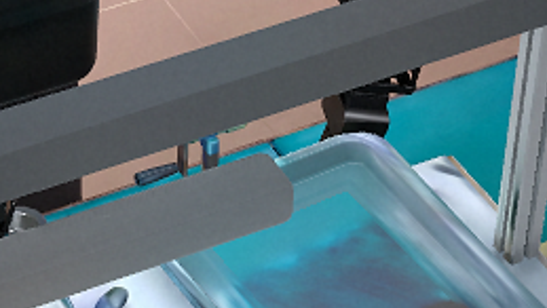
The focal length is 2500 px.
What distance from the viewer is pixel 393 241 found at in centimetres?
252.2

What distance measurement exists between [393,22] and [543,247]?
1.256 metres

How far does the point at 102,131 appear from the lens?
1566mm

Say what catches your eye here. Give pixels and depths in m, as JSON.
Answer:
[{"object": "blue-grey strip", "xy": [110, 304], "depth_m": 2.438}]

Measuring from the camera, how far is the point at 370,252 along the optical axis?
2509 mm

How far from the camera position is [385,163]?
8.491 feet

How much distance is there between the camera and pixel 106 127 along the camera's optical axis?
156.5 cm

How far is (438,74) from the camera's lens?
4.451 meters

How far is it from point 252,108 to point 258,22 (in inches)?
115.68

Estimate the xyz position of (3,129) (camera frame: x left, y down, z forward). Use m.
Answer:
(0.169, -0.015, 1.553)

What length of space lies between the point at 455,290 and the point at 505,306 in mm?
54

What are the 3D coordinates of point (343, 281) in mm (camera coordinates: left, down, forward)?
(-69, 126, 2476)

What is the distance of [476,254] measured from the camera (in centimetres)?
248.8

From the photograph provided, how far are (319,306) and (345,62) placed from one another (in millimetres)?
839

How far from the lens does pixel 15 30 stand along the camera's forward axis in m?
2.980
